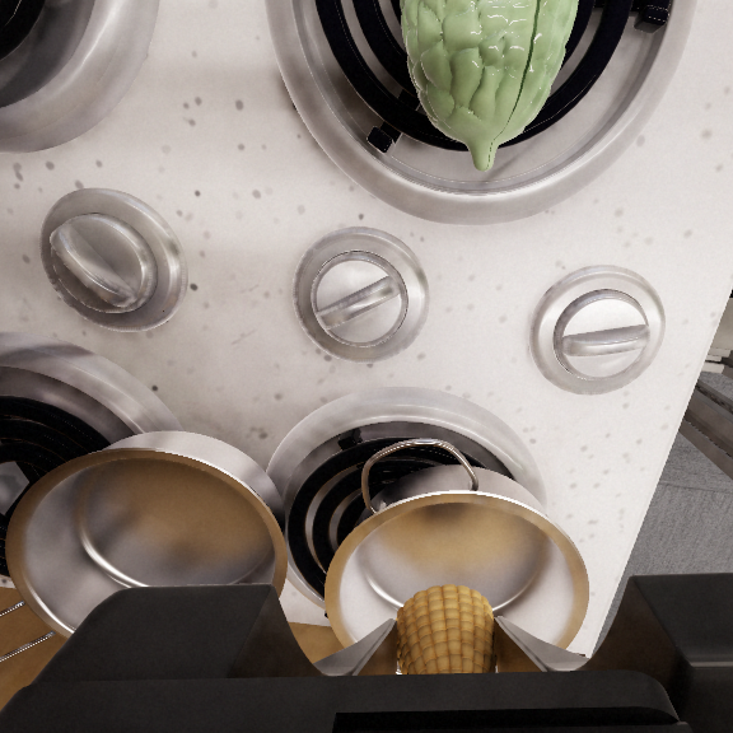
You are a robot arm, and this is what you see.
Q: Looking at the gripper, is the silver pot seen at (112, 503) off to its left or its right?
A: left
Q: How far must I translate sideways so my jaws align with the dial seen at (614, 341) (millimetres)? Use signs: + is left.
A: -60
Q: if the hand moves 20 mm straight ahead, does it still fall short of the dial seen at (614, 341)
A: Yes
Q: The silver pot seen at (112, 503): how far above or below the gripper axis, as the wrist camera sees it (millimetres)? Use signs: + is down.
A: -21
